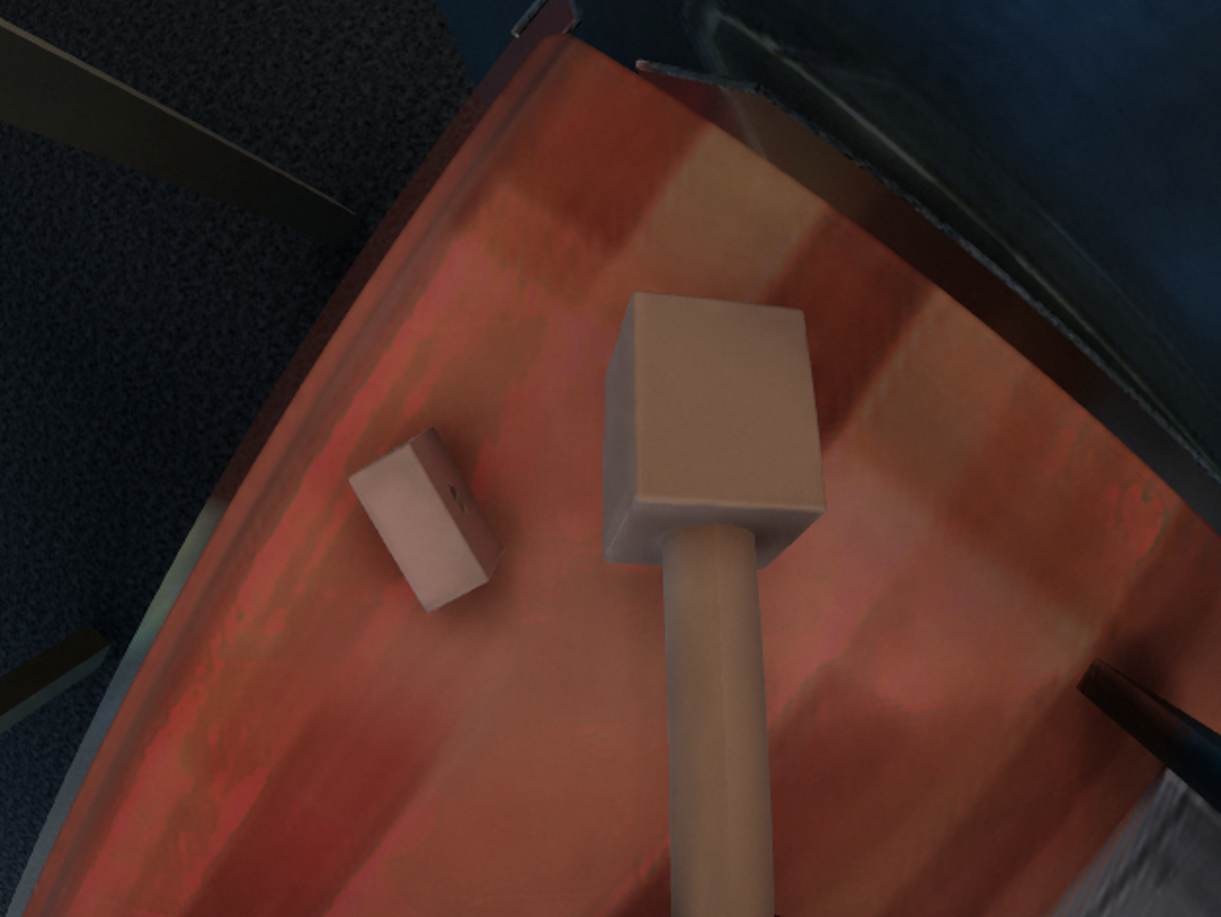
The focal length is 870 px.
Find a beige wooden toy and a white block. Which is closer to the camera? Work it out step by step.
Beige wooden toy: at (705, 385), depth ≈ 11.7 cm
White block: at (435, 555), depth ≈ 15.4 cm
Comparison: 11.7 < 15.4
Answer: beige wooden toy
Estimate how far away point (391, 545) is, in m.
0.15
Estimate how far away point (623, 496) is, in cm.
11.7
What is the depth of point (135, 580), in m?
0.73
